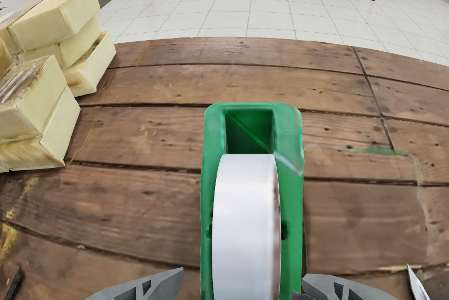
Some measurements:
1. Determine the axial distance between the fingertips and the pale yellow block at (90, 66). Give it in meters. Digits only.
0.245
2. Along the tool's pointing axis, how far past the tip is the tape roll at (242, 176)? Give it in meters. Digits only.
0.019
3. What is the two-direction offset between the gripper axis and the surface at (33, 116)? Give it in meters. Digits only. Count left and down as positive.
[0.229, -0.084]
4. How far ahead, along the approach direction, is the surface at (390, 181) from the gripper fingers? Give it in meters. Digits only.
0.145
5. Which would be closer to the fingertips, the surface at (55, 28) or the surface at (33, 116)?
surface at (33, 116)
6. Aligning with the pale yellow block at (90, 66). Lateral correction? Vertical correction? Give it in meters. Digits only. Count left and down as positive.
[0.233, -0.159]
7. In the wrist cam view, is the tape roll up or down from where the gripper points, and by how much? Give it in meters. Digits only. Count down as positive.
-0.046
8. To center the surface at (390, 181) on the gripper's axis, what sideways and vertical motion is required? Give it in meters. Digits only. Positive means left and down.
[-0.152, -0.010]
